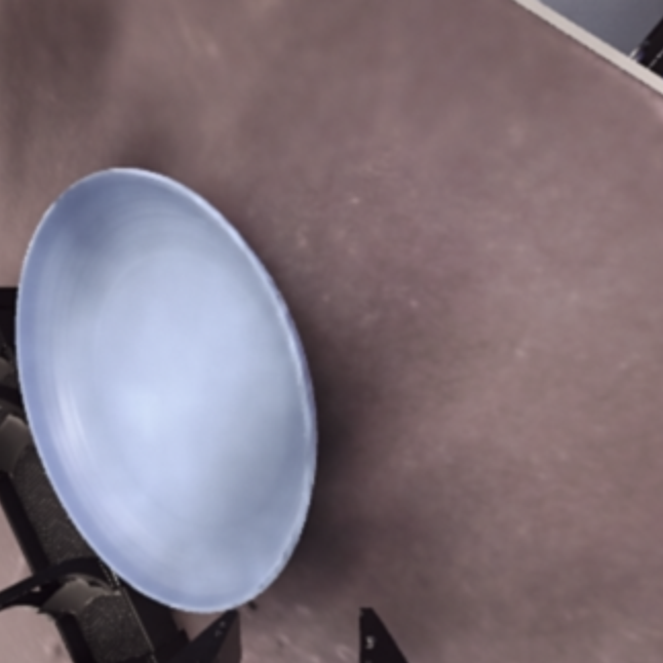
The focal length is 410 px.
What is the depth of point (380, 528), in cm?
16.8
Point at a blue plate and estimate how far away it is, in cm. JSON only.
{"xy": [196, 497], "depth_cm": 21.6}
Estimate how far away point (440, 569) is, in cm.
15.8
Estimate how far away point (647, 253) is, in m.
0.110
